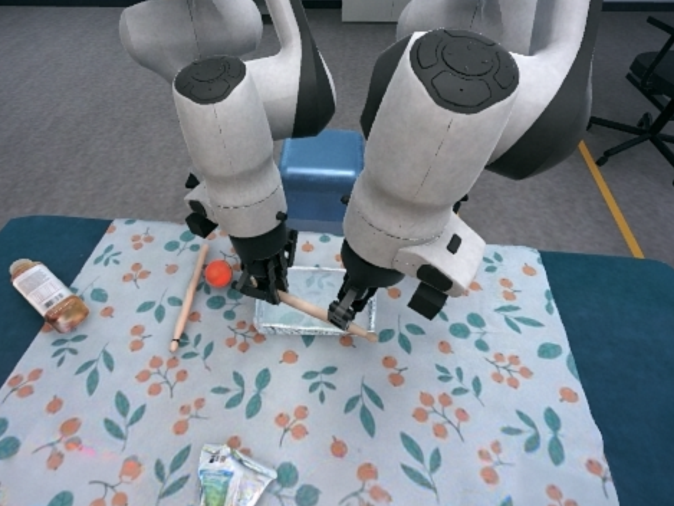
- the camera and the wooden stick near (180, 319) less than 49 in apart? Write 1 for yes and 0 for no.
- 1
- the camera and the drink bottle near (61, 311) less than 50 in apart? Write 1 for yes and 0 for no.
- 1
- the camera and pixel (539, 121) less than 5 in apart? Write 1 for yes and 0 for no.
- 0
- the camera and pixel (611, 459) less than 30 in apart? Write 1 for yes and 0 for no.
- 1
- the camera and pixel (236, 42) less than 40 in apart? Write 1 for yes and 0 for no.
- 1
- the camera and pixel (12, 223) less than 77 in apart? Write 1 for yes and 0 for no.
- 1
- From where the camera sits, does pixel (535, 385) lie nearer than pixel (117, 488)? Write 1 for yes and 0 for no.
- 0
